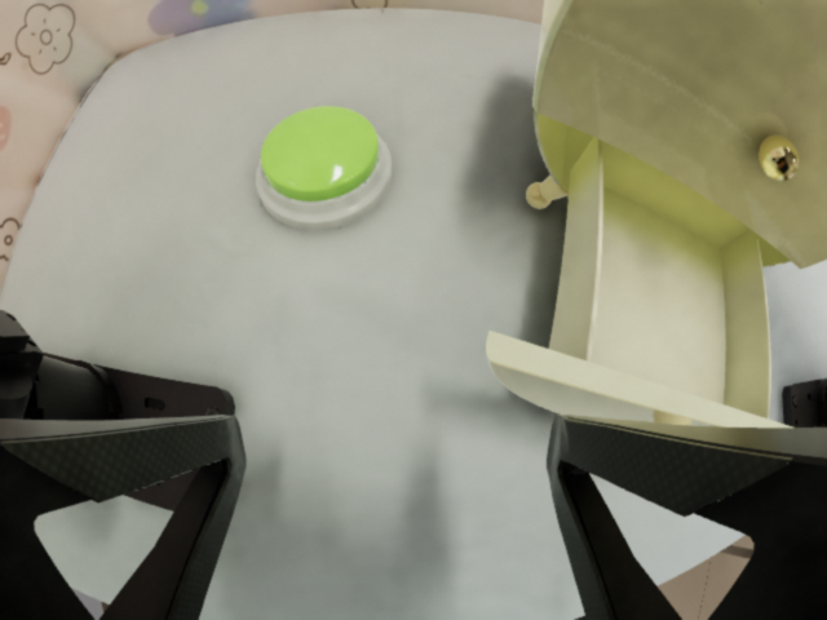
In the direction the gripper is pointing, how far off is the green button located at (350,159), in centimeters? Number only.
12.4
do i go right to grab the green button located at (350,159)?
nope
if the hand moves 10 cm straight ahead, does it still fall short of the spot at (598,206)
nope
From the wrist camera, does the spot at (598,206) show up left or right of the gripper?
right
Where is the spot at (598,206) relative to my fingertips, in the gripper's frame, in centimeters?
right: 8.6; up: 6.7; forward: 7.9
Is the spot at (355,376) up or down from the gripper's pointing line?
down
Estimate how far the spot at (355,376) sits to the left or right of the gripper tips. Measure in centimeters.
left: 2.5
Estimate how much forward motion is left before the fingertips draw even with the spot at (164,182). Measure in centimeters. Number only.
14.9
